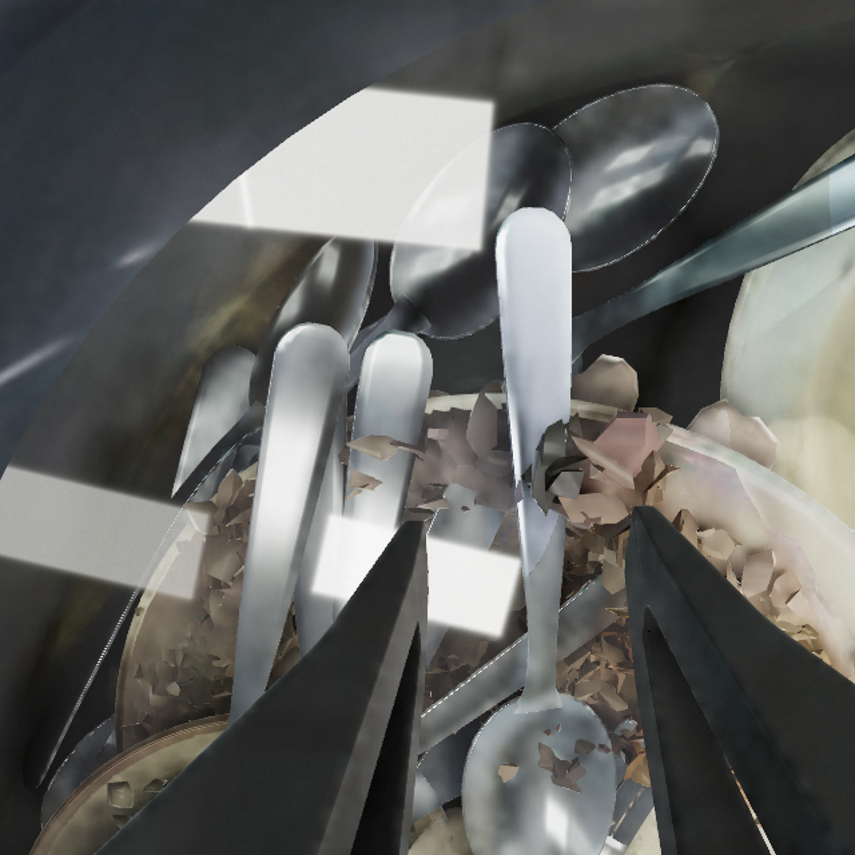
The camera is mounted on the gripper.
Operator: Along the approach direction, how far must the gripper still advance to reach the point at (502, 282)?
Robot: That'd be 2.1 in.
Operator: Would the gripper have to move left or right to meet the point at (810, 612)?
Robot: Right, no doubt.
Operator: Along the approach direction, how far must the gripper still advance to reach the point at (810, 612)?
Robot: Something like 0.8 in.
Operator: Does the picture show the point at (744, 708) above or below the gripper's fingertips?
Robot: In the picture, the point at (744, 708) is below the gripper's fingertips.
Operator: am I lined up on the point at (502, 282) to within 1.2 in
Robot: Yes
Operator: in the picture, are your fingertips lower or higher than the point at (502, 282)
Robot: The fingertips are lower in the picture.
